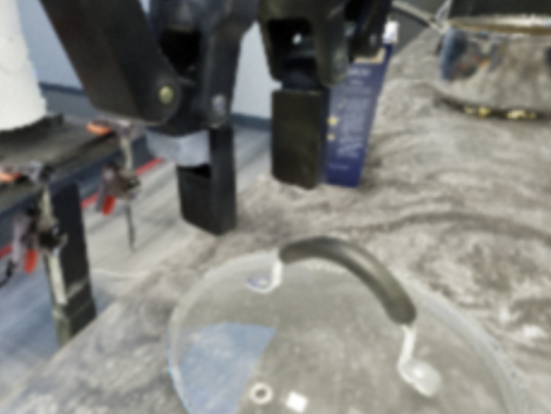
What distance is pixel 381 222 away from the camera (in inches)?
15.19

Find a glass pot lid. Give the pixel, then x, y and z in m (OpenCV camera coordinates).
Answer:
(309,328), at (0.011, 0.060, 0.229)

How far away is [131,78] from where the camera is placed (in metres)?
0.10

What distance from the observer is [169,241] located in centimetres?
182.4

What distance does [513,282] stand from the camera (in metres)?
0.34

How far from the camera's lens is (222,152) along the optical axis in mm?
130

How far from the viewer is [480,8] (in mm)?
927

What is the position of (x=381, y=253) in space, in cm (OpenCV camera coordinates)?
(6.5, 3.3, 34.6)

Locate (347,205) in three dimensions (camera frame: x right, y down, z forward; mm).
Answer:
(50, -1, 405)

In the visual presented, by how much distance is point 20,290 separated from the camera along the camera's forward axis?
1429 mm

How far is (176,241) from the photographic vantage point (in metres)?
1.83
